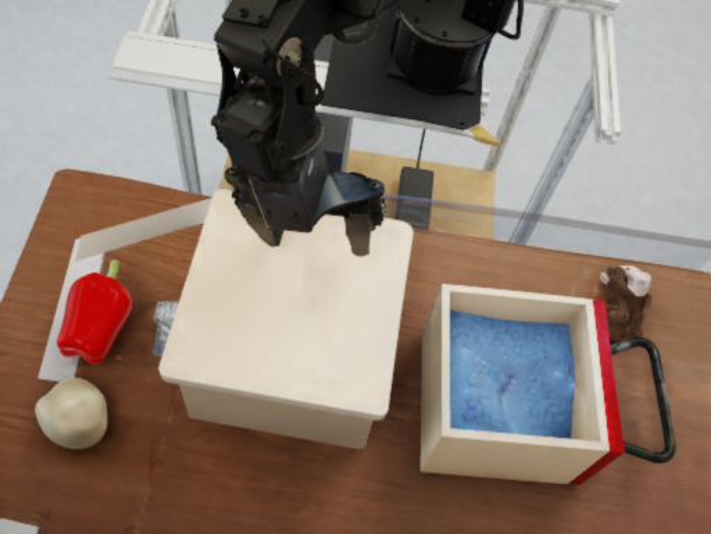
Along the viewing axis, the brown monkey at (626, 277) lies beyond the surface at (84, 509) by 0.097 metres.
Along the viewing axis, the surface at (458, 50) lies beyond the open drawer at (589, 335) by 0.128 metres.
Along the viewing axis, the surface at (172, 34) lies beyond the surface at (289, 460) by 0.266 metres.
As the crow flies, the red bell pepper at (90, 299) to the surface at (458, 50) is 0.377 metres.
